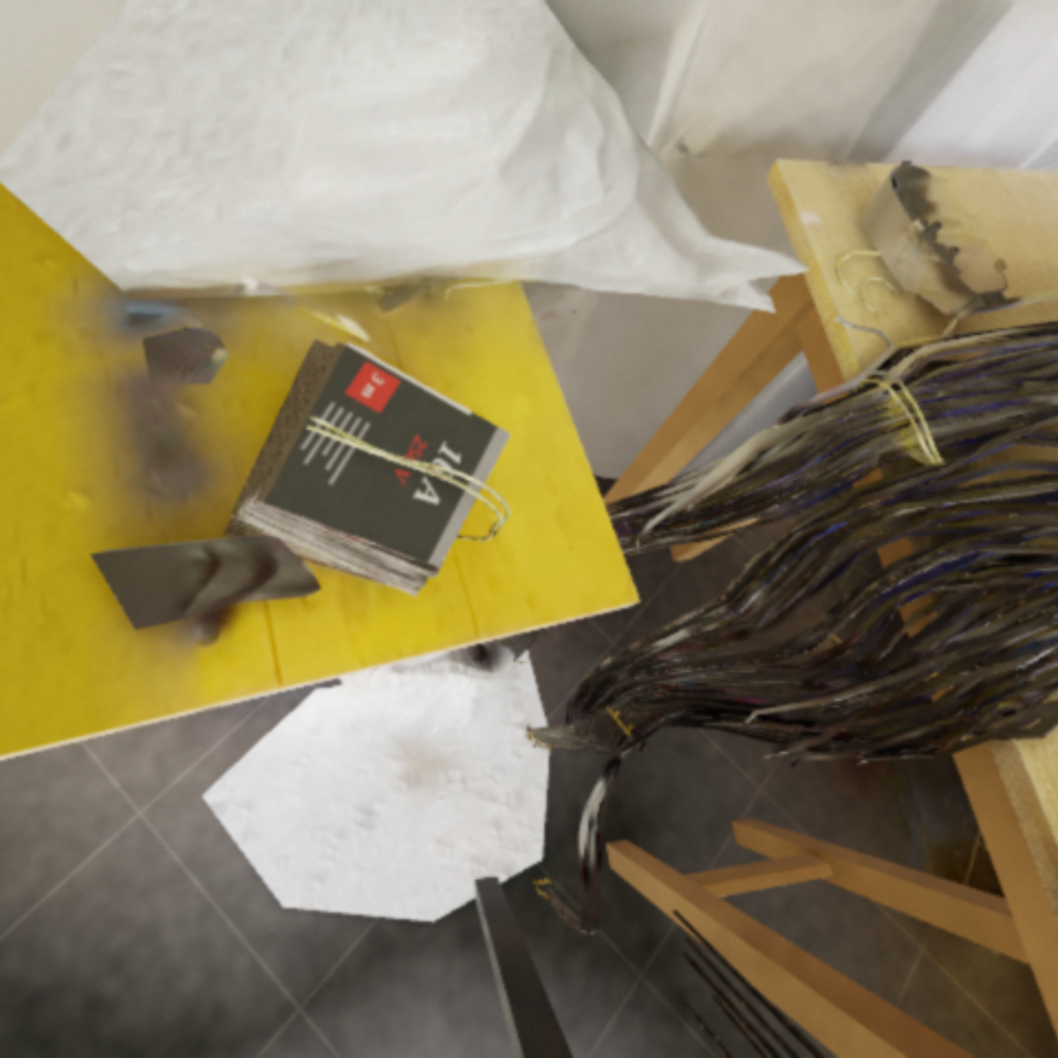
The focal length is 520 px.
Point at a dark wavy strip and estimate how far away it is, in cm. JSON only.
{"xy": [168, 576], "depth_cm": 31.4}
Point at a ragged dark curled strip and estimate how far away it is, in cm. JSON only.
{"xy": [926, 254], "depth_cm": 36.6}
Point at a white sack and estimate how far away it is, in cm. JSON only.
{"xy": [188, 122], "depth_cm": 33.9}
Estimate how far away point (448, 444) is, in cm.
28.5
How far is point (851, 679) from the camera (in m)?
0.330
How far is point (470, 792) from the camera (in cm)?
103.2
